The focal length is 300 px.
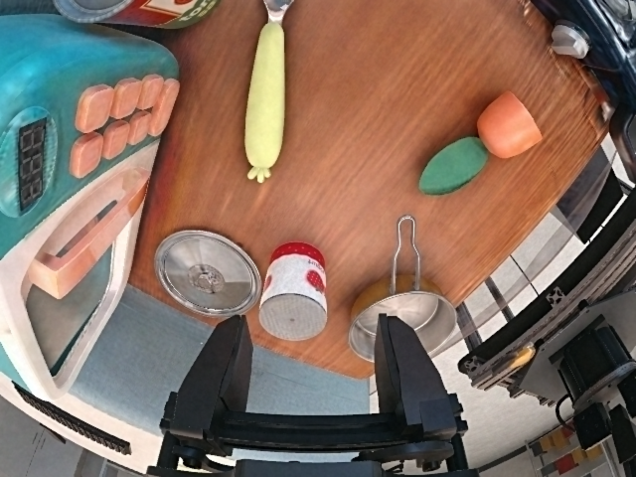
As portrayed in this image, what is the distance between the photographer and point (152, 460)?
0.600m

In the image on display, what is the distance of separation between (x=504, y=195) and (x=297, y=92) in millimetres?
172

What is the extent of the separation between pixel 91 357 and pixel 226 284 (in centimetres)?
22.8

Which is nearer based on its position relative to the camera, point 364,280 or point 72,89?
point 72,89

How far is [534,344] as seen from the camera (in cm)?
27.4

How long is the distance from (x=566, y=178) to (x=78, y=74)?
32.0 centimetres

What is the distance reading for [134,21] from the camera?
96mm

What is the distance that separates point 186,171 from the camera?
0.198 m

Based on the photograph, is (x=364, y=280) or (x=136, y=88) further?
(x=364, y=280)

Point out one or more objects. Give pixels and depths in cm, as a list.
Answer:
- silver lid (196,277): 24.5 cm
- keyboard (115,443): 49.5 cm
- pot (427,324): 28.0 cm
- stove knob (573,45): 11.3 cm
- green handled spoon (268,87): 15.4 cm

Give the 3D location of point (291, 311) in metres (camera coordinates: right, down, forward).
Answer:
(-0.017, 0.046, 0.186)

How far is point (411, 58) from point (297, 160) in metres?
0.100

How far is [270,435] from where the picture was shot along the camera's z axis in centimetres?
7.7

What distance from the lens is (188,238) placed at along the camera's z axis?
0.746 feet

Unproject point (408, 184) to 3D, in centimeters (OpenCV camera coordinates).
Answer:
(6.4, -3.8, 20.4)

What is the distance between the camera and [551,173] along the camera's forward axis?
193 mm

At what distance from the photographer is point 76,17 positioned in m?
0.072

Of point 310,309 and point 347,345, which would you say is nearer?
point 310,309
